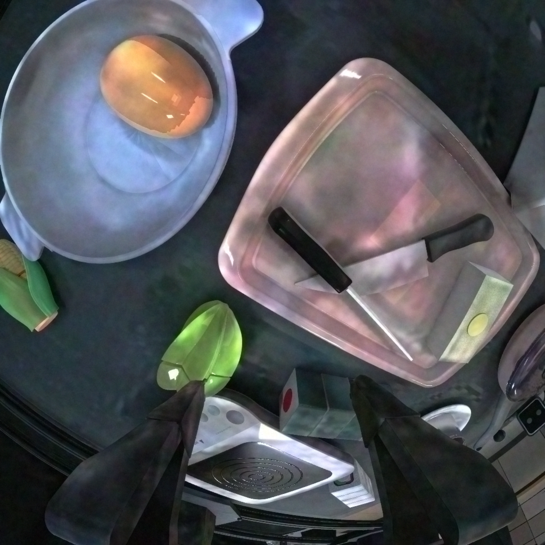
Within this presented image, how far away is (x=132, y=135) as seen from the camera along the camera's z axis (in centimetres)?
12.7

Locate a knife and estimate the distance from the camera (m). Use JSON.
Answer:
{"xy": [410, 256], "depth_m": 0.150}

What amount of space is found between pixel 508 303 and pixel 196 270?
0.238 m

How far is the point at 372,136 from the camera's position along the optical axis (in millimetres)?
131

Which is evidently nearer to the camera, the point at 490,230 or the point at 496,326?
the point at 490,230

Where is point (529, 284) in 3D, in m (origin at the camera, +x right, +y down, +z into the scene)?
(0.209, 0.010, 0.159)

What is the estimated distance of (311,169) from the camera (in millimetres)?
139

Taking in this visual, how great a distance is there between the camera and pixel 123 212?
135 millimetres

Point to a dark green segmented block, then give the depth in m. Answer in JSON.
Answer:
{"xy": [333, 396], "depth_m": 0.180}

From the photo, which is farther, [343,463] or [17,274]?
[343,463]

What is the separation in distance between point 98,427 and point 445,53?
464 mm

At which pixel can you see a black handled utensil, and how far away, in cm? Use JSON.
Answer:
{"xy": [288, 231], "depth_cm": 13.4}

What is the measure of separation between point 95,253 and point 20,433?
0.518 metres

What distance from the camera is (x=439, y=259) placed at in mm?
161

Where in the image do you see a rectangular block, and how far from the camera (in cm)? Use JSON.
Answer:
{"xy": [461, 314], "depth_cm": 15.5}

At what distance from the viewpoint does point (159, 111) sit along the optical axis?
9.1cm

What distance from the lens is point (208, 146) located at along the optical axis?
0.408 ft

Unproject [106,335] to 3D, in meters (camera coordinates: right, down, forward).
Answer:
(-0.130, 0.049, 0.188)

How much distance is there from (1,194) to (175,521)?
241 mm

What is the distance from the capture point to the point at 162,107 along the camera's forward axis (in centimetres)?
9.0

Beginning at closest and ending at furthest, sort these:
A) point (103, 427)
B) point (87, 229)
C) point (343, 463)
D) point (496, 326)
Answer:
point (87, 229) → point (496, 326) → point (343, 463) → point (103, 427)
